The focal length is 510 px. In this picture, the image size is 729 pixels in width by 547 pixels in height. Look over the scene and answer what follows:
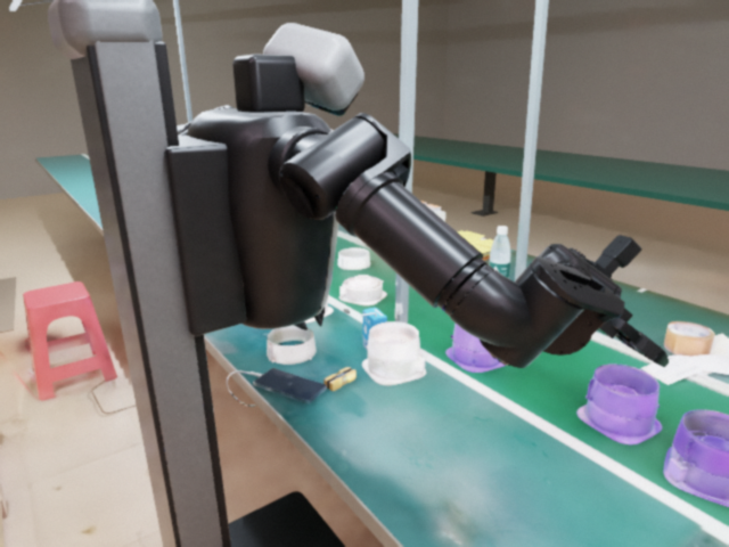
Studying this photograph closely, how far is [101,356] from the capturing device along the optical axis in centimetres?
255.6

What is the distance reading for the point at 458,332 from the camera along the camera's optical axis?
1.261m

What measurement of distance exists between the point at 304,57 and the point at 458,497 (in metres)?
0.751

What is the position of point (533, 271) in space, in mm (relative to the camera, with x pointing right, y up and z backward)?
(187, 2, -568)

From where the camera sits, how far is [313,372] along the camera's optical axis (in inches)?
48.75

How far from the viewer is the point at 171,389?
787mm

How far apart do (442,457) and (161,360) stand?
1.734 ft

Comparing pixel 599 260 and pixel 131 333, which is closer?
pixel 131 333

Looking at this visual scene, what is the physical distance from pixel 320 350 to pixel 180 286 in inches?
24.95

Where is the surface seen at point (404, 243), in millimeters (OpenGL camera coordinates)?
(46, 34, -584)

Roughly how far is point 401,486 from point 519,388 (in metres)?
0.423

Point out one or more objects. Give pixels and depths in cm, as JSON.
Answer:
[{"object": "purple plastic component", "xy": [635, 402], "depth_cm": 97.8}, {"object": "white ring", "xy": [295, 354], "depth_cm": 127.0}, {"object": "red plastic stool", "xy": [70, 294], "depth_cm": 249.1}, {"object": "dark phone", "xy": [275, 382], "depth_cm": 117.9}]

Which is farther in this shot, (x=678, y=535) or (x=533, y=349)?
(x=678, y=535)

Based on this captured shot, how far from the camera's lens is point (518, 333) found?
0.565 meters

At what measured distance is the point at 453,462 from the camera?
3.087ft

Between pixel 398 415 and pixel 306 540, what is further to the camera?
pixel 306 540

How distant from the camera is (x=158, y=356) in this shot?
2.495ft

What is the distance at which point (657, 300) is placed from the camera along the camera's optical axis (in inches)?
63.91
